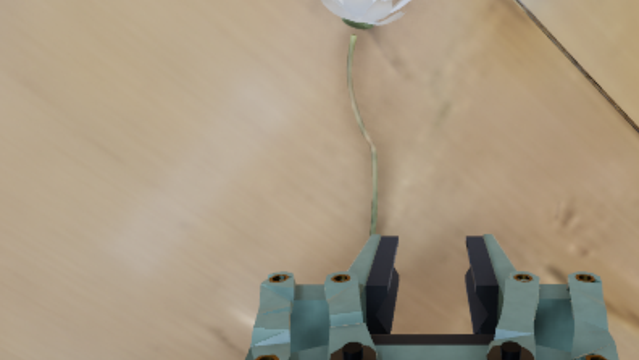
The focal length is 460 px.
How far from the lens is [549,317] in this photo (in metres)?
0.13

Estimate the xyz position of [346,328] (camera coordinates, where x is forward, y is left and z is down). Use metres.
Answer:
(0.117, -0.008, 0.037)

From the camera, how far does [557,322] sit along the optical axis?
128 mm

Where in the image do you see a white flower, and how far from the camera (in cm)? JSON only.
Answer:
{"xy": [365, 12], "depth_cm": 18.5}

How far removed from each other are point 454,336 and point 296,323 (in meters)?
0.05

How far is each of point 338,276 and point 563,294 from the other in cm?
7.1

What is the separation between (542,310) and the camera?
12.8cm

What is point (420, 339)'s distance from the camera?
4.55 inches

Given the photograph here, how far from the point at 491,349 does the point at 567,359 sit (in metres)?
0.02

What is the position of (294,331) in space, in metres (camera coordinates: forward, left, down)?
(0.149, 0.006, 0.046)

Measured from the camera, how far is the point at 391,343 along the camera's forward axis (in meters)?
0.12

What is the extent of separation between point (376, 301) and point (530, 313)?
55 millimetres

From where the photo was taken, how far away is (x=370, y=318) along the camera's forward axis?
0.15m

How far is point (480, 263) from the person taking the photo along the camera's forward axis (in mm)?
160

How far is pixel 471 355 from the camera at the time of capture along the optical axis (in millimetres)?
106
